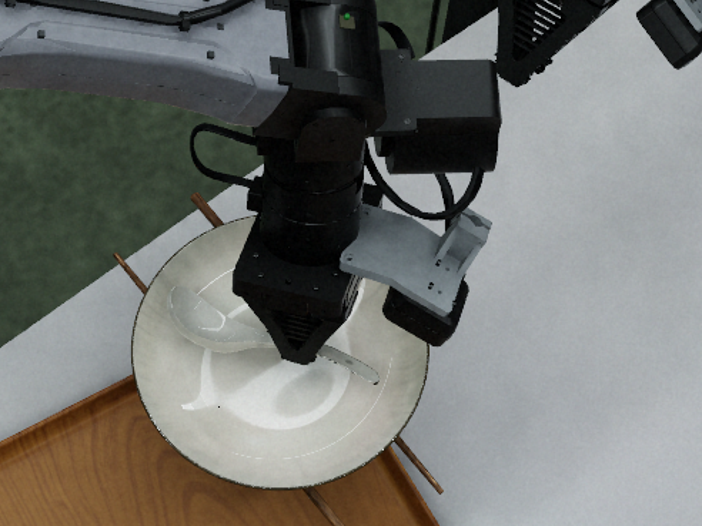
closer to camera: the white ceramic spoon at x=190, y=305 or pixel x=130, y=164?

white ceramic spoon at x=190, y=305

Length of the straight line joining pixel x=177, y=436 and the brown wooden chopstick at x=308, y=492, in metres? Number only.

0.09

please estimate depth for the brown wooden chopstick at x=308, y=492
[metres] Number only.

1.92

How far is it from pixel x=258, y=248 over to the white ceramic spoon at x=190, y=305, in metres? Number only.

0.11

